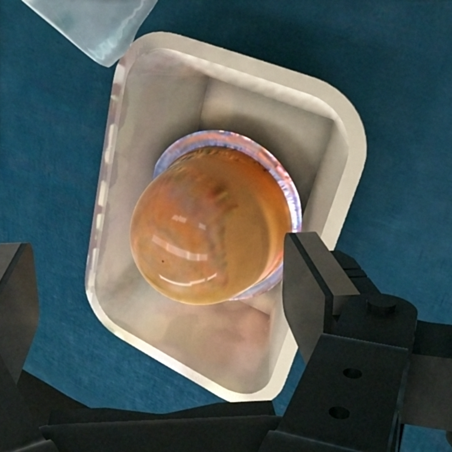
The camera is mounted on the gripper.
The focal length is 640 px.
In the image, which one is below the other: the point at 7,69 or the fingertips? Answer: the fingertips
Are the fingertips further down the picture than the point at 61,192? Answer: yes
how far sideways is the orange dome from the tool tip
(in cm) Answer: right by 3.2
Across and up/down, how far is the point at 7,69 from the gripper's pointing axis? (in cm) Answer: left by 9.5; up by 1.9
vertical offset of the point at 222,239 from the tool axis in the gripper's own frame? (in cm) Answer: down by 3.7
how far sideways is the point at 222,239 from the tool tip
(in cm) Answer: right by 2.8
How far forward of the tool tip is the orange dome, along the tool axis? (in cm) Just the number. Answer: 12.3
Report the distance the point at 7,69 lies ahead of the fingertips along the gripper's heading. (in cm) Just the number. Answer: 28.1
